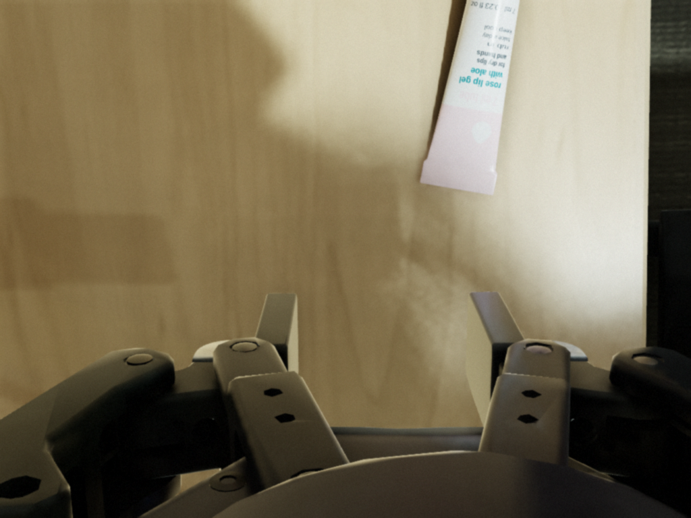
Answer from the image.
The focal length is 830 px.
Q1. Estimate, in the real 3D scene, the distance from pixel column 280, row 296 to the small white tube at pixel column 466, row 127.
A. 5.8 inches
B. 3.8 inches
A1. B

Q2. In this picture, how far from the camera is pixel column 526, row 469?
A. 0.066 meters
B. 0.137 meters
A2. A

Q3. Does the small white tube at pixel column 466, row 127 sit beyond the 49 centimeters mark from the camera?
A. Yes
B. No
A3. B

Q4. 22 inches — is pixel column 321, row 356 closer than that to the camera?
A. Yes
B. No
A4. A

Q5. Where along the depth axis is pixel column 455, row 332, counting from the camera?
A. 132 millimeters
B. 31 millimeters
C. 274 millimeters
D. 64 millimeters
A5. C

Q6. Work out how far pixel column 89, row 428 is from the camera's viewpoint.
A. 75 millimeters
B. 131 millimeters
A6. B

